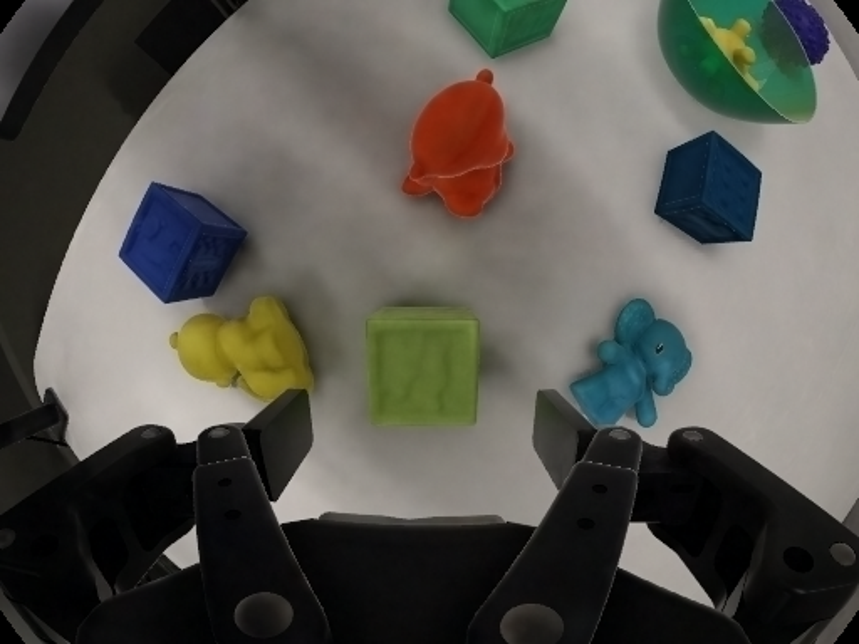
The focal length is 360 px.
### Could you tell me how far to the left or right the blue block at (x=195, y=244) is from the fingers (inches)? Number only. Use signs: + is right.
-4.9

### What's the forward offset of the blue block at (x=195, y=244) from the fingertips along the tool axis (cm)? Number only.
4.5

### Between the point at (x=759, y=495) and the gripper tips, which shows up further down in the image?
The point at (x=759, y=495)

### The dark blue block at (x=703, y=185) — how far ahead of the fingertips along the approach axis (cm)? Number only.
4.5

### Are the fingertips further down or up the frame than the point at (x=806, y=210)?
Down

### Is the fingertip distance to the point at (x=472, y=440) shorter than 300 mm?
Yes

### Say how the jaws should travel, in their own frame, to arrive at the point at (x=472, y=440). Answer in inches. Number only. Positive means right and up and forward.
+1.3, -2.6, +3.8

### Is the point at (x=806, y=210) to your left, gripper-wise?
No

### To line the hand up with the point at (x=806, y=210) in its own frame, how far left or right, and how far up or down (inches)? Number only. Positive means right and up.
+15.4, +5.2

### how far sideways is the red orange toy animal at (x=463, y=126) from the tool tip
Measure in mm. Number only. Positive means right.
+17

